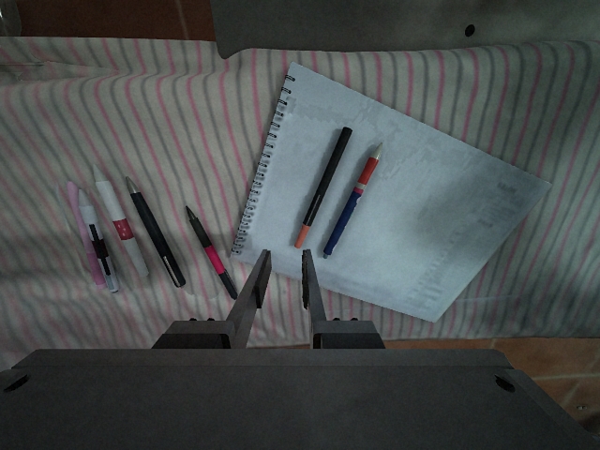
the spiral notebook at (479, 197) range from camera (millimeters): 195
the navy pen at (361, 188) compared to the spot at pixel (83, 292), nearer: navy pen at (361, 188)
depth of the white pen at (107, 263) (millimeters): 222
depth of the spot at pixel (196, 71) (millimeters): 191
the spot at pixel (101, 445) compared to the black pen at (152, 228), nearer: spot at pixel (101, 445)
the spot at pixel (559, 291) range from camera (millimeters): 242
measured depth of the spot at pixel (91, 31) (millimeters): 500
camera range to the spot at pixel (173, 131) (millimeters): 179
